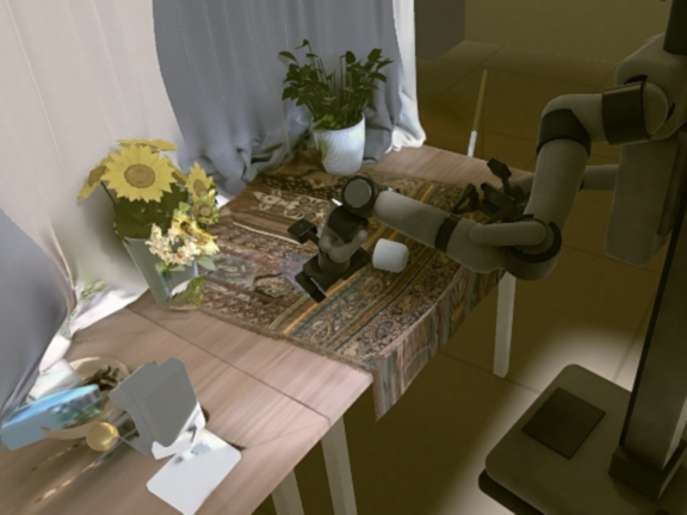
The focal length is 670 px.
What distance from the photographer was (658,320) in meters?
1.353

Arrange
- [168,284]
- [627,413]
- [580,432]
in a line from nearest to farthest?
[168,284]
[627,413]
[580,432]

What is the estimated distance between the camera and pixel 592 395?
6.143 ft

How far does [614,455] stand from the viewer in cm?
161.7

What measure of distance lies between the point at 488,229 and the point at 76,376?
83.6cm

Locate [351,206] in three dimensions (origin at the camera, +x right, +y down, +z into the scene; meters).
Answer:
(0.013, -0.083, 1.088)

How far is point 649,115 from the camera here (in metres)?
1.019

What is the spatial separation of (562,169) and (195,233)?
741 millimetres

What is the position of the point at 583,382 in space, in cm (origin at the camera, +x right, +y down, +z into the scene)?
(70.1, 36.4, 191.3)

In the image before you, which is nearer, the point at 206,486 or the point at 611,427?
the point at 206,486

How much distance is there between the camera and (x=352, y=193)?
1.085 metres

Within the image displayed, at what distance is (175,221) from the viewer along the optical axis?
1345mm

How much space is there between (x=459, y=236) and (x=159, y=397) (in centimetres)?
55.4

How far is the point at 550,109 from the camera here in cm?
110.9

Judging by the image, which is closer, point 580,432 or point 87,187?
point 87,187

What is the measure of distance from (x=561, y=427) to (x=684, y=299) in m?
0.635

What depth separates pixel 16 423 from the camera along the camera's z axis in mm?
1204
